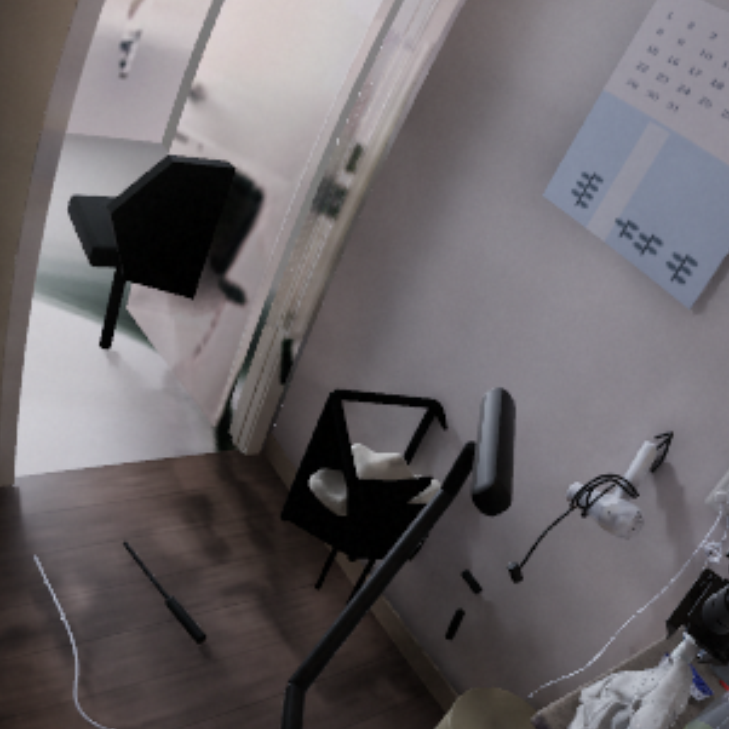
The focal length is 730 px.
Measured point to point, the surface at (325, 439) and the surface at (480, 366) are 1.4 feet apart.
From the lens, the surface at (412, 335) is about 6.3 feet away.
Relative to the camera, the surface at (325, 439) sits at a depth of 5.8 feet.
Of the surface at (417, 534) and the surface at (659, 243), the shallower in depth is the surface at (417, 534).
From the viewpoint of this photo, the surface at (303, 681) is 1.8 feet away.
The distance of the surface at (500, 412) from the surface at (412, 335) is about 4.2 feet.
